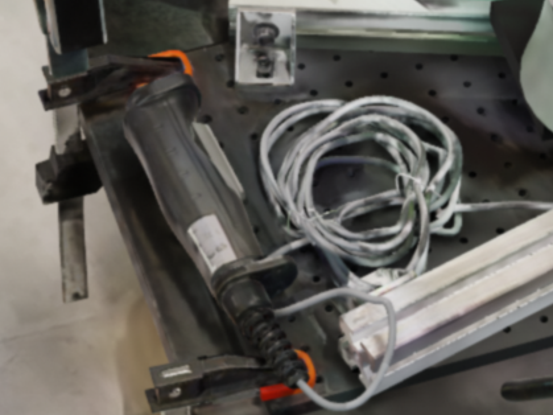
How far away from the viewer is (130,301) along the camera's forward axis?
2.882 m

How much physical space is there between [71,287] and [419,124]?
0.320 m

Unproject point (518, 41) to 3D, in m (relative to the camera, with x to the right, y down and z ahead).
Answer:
(0.161, -0.110, 2.046)

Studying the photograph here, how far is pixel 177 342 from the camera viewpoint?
6.452 feet

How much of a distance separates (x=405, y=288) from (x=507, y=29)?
0.221 m

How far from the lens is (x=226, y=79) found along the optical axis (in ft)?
6.870

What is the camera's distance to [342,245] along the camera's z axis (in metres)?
1.974

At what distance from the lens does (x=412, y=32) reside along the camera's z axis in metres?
2.105

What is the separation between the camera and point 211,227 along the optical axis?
1952 millimetres

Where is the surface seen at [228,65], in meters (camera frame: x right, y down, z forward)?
(-0.033, -0.097, 2.103)

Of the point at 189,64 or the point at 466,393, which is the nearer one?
the point at 466,393

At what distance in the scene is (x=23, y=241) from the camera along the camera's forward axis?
9.606 ft

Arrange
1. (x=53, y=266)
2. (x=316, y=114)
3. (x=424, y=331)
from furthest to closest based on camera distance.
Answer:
(x=53, y=266)
(x=316, y=114)
(x=424, y=331)

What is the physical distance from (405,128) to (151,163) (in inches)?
6.69

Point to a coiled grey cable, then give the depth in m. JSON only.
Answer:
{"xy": [392, 122], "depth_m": 2.024}

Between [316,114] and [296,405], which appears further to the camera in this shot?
[316,114]

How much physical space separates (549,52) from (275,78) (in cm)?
21.0

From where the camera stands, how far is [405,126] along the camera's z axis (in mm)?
2023
